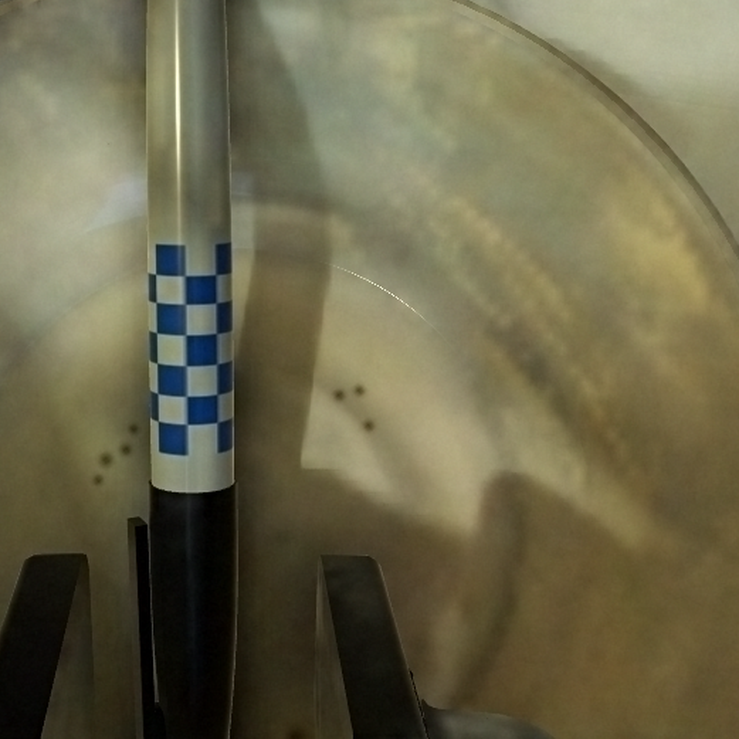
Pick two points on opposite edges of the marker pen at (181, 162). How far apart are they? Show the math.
True span: about 1.1 cm
Endpoints: (146, 163), (229, 162)
Span in pixels = sqrt((229 - 146)^2 + (163 - 162)^2) = 83 px
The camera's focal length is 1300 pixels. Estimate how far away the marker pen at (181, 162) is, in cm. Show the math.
Depth = focal length * true span / span in pixels = 1300 * 1.1 / 83 = 17.2 cm
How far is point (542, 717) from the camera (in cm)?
17.8
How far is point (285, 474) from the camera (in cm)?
19.9
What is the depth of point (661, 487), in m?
0.17
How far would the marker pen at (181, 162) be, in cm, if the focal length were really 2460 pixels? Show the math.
Depth = focal length * true span / span in pixels = 2460 * 1.1 / 83 = 32.6 cm
